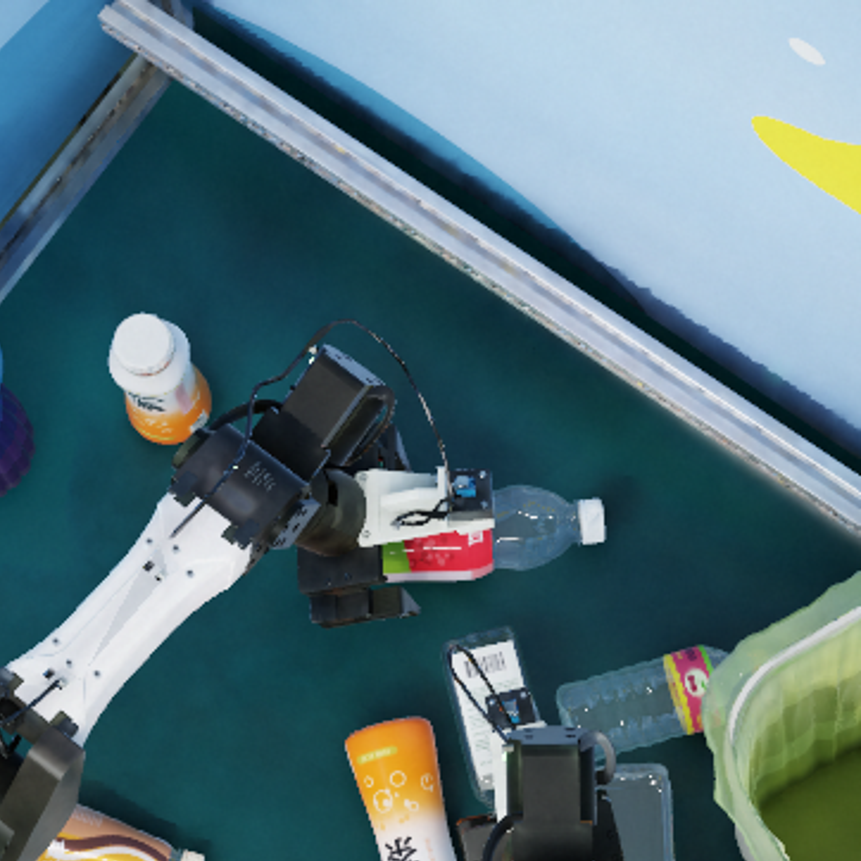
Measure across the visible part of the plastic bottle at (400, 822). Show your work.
Real span ≈ 5.0 cm
Endpoints: (373, 829), (444, 813)
Span in pixels = √((444 - 373)² + (829 - 813)²) = 73 px
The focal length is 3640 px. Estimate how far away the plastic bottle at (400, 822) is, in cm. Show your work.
Depth = focal length × real span / span in pixels = 3640 × 5.0 / 73 = 249.3 cm
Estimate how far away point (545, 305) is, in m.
2.538
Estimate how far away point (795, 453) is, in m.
2.506
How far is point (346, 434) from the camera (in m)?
2.372
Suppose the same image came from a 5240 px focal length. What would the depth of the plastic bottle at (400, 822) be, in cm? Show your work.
Depth = focal length × real span / span in pixels = 5240 × 5.0 / 73 = 358.9 cm
